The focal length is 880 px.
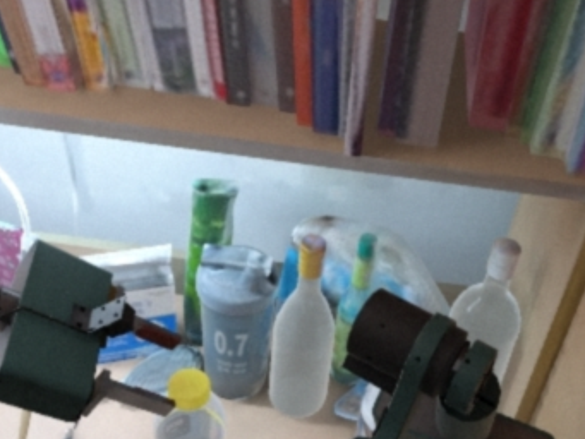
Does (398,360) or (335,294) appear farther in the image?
(335,294)

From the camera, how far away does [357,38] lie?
0.691 meters

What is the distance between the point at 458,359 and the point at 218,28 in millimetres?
355

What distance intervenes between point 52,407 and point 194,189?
381 mm

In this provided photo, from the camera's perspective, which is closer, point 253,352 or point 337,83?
point 337,83

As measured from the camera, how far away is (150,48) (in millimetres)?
790

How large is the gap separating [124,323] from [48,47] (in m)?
0.241

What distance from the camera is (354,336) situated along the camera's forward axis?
2.006 ft

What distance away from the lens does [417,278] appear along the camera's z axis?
1.055 metres

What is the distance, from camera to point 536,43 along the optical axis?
739 mm

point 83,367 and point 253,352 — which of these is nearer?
point 83,367

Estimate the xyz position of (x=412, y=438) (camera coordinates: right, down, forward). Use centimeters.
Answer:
(10.2, 18.7, 73.7)

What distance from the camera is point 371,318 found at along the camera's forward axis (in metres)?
0.607

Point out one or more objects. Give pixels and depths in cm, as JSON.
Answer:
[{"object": "grey shaker bottle", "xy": [235, 336], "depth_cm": 104.6}]

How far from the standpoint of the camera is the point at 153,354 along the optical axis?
1150 millimetres

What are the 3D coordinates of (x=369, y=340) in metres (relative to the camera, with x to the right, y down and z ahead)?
(0.054, 0.084, 0.606)

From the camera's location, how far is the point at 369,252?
101.7cm

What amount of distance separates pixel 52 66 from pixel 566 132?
0.452m
